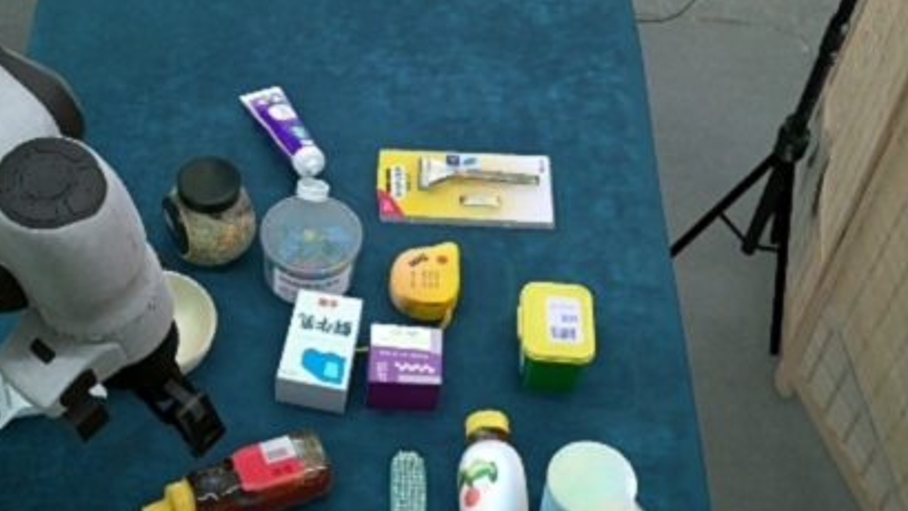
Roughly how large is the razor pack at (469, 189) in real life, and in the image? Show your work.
True span ≈ 18.7 cm
Edge pixels: (377, 185), (552, 193)
Span in the image = √((552 - 377)² + (193 - 185)²) = 175 px
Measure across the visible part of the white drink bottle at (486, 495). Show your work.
True span ≈ 5.8 cm
Edge pixels: (460, 497), (525, 494)
Span in the image = √((525 - 460)² + (497 - 494)²) = 65 px
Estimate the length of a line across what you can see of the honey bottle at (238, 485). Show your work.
True span ≈ 12.5 cm
Edge pixels: (190, 502), (326, 457)
Span in the image = √((326 - 190)² + (502 - 457)²) = 143 px
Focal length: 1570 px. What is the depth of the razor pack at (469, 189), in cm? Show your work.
Depth = focal length · true span / span in the image = 1570 · 18.7 / 175 = 167.8 cm
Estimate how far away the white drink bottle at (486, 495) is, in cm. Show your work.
Depth = focal length · true span / span in the image = 1570 · 5.8 / 65 = 140.1 cm
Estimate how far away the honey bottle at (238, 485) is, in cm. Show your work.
Depth = focal length · true span / span in the image = 1570 · 12.5 / 143 = 137.2 cm
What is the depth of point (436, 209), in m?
1.646
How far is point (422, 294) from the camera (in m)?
1.540
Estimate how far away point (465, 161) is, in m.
1.696
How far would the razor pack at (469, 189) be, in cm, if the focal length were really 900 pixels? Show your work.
Depth = focal length · true span / span in the image = 900 · 18.7 / 175 = 96.2 cm
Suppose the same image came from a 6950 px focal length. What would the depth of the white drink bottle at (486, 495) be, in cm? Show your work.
Depth = focal length · true span / span in the image = 6950 · 5.8 / 65 = 620.2 cm
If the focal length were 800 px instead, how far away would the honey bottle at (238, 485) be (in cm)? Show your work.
Depth = focal length · true span / span in the image = 800 · 12.5 / 143 = 69.9 cm
